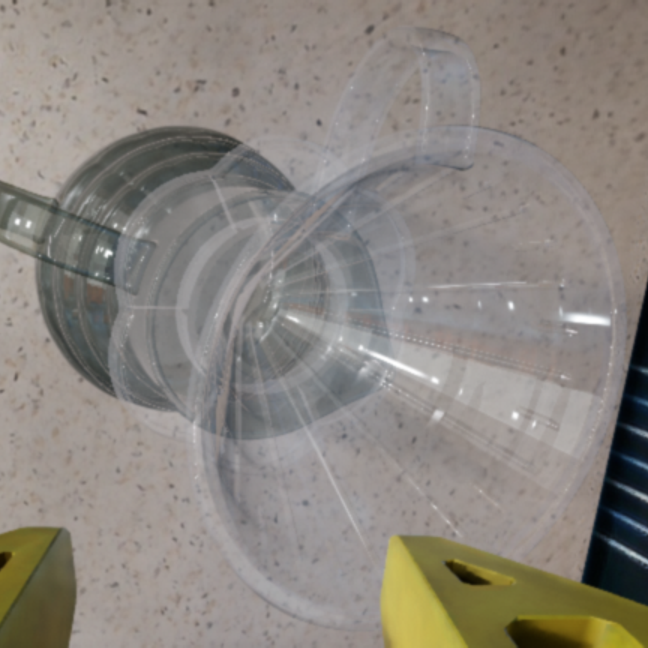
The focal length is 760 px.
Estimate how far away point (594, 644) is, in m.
0.07
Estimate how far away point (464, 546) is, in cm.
8.4
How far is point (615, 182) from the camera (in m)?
0.40
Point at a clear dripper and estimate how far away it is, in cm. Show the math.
Position in the image: (482, 374)
Endpoints: (247, 141), (527, 554)
Span in the image = sqrt((527 - 247)^2 + (554 - 141)^2) = 499 px
Physical span: about 12.3 cm
Depth = focal length * physical span / span in the image = 760 * 12.3 / 499 = 18.7 cm
